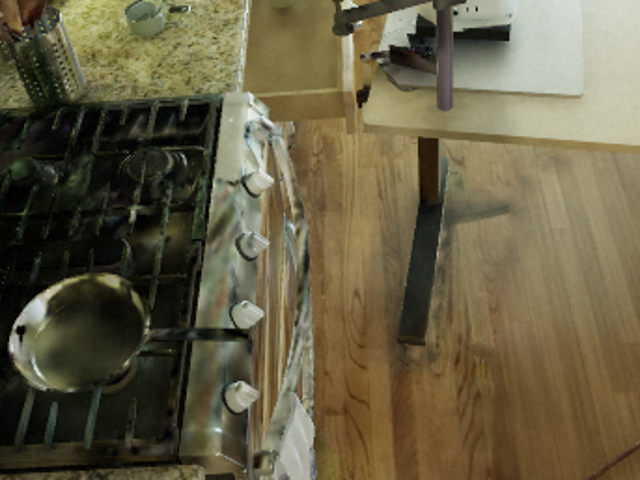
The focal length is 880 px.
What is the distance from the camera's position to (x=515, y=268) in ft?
8.38

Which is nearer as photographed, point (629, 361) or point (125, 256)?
point (125, 256)

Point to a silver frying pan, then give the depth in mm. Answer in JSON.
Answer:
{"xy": [109, 324], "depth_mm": 1411}

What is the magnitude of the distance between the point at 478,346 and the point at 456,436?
264mm

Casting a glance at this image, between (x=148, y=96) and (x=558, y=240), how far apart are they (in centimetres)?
136.2

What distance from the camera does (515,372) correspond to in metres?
2.35

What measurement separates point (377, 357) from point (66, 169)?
42.85 inches

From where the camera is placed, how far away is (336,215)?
274.2cm

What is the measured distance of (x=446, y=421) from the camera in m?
2.29

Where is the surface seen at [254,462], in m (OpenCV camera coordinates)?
(-0.096, 0.327, 1.371)

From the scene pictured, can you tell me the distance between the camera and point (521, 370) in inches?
92.57

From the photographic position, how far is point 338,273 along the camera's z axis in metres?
2.60

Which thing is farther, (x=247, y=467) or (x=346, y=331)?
(x=346, y=331)

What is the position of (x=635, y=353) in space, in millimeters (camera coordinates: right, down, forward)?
(833, 296, 2347)

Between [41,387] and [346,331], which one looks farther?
[346,331]

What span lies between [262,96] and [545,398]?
108.7 cm

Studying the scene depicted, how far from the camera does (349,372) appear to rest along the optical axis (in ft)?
7.88

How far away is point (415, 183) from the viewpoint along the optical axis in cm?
279.2
